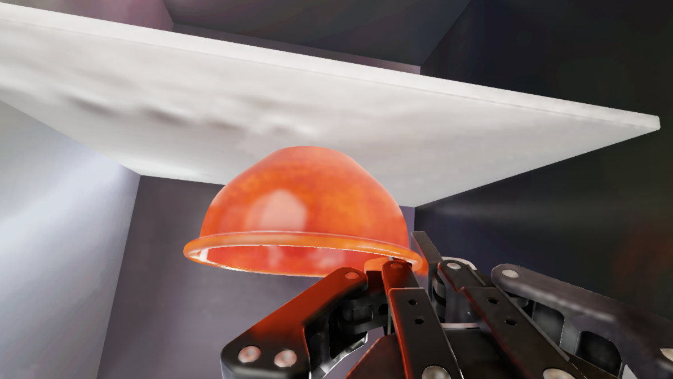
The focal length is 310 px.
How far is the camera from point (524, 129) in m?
0.139

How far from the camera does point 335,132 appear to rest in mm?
159

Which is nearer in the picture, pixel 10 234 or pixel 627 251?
pixel 627 251

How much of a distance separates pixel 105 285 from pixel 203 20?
0.286 metres

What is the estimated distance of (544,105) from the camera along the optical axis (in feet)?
0.397

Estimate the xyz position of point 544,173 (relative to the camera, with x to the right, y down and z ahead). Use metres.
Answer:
(0.118, -0.009, 0.183)

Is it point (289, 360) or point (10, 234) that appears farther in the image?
point (10, 234)

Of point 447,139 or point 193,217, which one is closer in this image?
point 447,139

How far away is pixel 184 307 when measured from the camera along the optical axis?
298 mm

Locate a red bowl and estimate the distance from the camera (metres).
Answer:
(262, 218), 0.110 metres

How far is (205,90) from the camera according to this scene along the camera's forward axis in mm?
127

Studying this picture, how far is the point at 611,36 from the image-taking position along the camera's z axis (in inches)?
6.05

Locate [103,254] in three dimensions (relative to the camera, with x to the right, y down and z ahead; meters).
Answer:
(-0.201, 0.056, 0.265)

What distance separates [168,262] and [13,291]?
0.421ft

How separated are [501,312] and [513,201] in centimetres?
13.8

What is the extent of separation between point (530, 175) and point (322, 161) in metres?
0.138

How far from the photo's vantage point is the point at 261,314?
30.9cm

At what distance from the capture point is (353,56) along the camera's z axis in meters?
0.380
